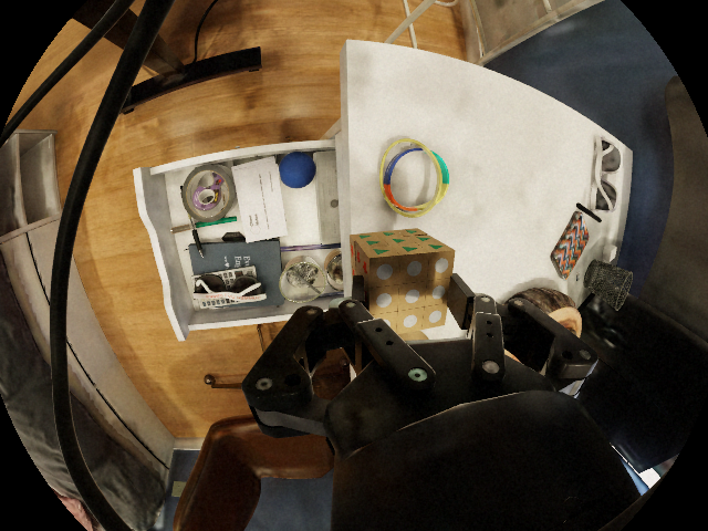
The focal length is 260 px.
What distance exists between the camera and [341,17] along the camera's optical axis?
2.273 feet

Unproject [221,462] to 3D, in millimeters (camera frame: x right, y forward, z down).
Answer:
(-470, 648, 702)

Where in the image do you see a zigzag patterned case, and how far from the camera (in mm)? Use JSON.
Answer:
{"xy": [569, 242], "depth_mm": 326}

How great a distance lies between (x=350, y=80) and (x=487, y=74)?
16.9 cm

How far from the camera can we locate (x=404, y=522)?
0.025 meters

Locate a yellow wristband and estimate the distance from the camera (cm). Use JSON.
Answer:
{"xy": [416, 214], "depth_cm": 23.9}

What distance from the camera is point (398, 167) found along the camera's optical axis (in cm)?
23.7

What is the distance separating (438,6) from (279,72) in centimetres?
83.3

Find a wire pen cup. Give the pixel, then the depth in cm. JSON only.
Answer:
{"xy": [587, 285], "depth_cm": 39.8}

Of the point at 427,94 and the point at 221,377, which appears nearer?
the point at 427,94

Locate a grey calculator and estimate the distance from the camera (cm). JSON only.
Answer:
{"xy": [230, 273], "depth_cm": 44.0}

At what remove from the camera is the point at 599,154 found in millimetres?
285

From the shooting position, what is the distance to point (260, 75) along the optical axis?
2.393 feet

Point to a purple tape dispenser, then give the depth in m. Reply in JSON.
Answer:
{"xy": [217, 183], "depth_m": 0.381}

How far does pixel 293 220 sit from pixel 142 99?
77.0 cm

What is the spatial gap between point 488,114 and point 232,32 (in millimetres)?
1017

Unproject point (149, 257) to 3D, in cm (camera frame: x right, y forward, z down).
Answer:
(-85.5, 85.2, -3.5)

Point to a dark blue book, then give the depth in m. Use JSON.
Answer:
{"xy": [263, 257], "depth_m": 0.456}

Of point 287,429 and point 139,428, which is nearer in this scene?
point 287,429

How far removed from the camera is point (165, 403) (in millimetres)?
1116

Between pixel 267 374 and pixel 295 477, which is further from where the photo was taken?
pixel 295 477

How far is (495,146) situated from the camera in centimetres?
25.2

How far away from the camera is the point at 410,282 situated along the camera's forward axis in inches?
6.04
